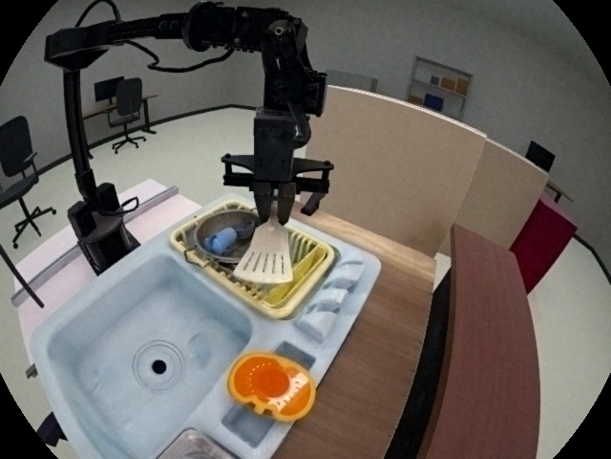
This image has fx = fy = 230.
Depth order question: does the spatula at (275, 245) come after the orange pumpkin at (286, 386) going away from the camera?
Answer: Yes
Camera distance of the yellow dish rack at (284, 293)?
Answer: 26.5 centimeters
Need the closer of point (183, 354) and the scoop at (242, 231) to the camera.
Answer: Point (183, 354)
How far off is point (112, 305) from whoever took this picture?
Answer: 20.2 centimeters
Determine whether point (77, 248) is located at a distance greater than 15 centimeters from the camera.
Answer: Yes
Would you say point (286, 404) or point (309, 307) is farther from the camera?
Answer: Point (309, 307)
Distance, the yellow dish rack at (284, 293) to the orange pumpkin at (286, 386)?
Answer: 13.4 centimeters
